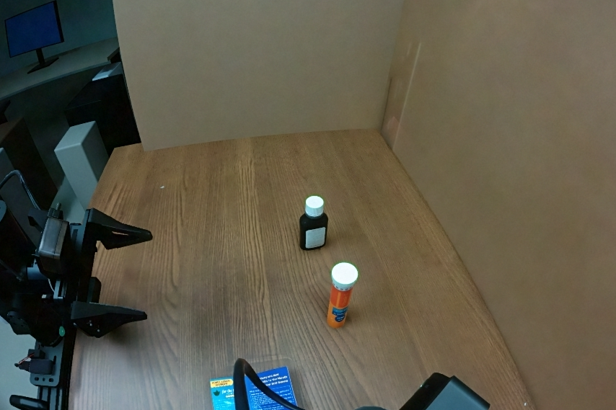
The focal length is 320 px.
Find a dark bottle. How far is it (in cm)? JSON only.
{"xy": [315, 226], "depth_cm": 53.7}
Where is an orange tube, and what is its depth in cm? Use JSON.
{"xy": [337, 310], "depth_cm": 43.7}
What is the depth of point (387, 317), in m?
0.50
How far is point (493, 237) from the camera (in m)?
0.51
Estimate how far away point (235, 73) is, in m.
0.71
